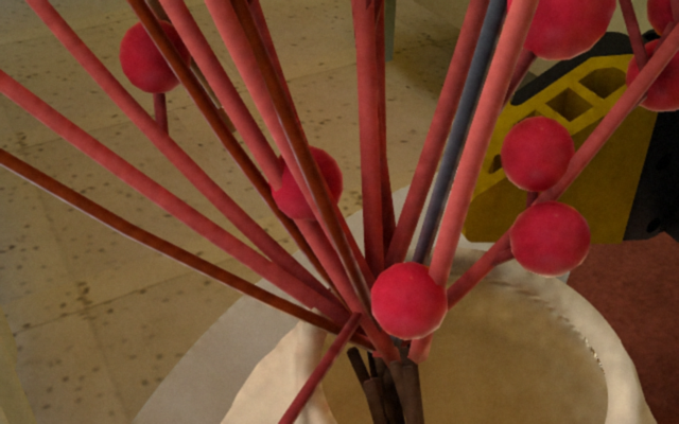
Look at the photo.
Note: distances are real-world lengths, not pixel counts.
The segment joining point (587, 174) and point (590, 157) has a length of 7.0 cm.
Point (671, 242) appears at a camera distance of 33.8 cm.
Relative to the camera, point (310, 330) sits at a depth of 14.1 cm.
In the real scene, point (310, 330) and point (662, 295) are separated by 22.5 cm, point to point.
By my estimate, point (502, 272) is 15.6 cm from the camera.
